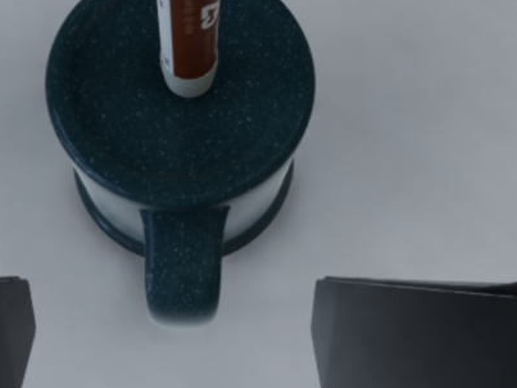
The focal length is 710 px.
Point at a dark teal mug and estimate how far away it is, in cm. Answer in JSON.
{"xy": [236, 172], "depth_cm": 23.8}
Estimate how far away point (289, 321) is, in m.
0.313
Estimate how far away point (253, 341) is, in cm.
31.0
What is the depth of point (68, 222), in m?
0.328
